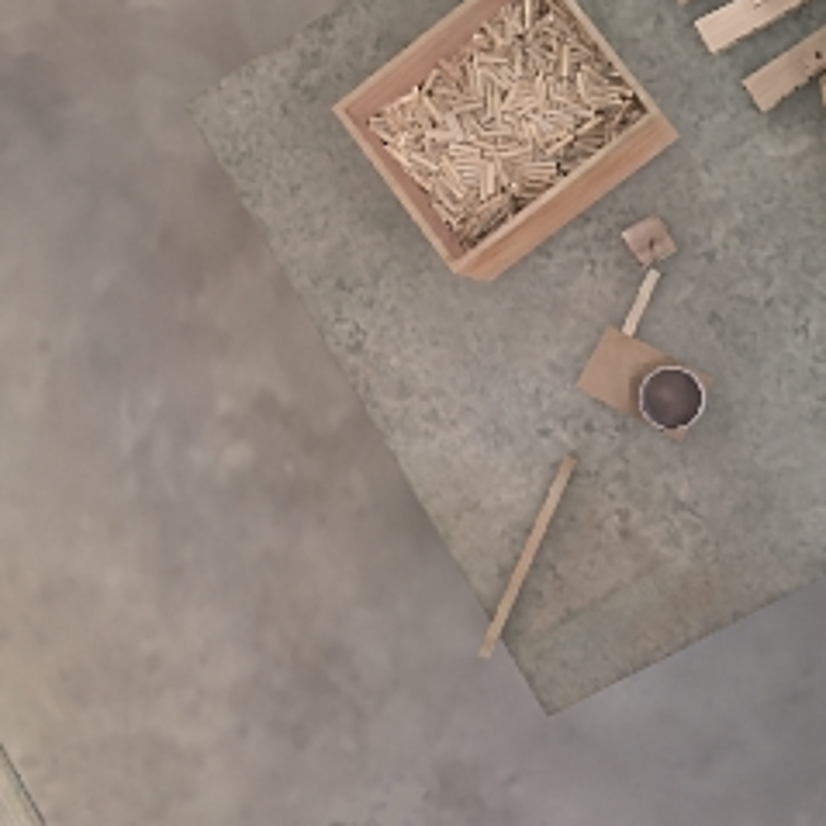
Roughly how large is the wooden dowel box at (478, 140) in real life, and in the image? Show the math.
Physical size ~ 31.1 cm
Opposite edges: (401, 200), (606, 41)
Size in pixels = sqrt((606 - 401)**2 + (200 - 41)**2) = 259 px
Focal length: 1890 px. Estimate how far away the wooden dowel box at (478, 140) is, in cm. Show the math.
Distance from the camera = focal length * physical size / size in pixels = 1890 * 31.1 / 259 = 226.9 cm
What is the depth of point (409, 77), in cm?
239.8
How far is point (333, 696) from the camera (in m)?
3.329
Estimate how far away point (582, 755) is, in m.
3.206
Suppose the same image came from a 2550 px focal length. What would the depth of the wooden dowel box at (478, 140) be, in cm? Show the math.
Distance from the camera = focal length * physical size / size in pixels = 2550 * 31.1 / 259 = 306.2 cm
